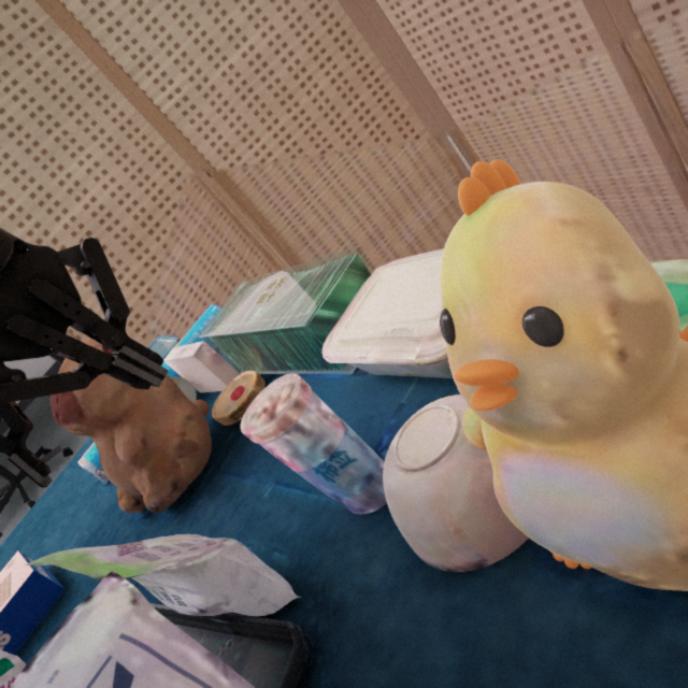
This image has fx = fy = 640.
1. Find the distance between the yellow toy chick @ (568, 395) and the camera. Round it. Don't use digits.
nine inches
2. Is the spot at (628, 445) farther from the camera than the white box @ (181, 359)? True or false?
false
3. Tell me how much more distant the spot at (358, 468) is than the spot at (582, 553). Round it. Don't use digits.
seven inches
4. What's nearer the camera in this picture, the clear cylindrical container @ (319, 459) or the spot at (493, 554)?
the spot at (493, 554)
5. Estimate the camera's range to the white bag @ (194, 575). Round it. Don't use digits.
sixteen inches
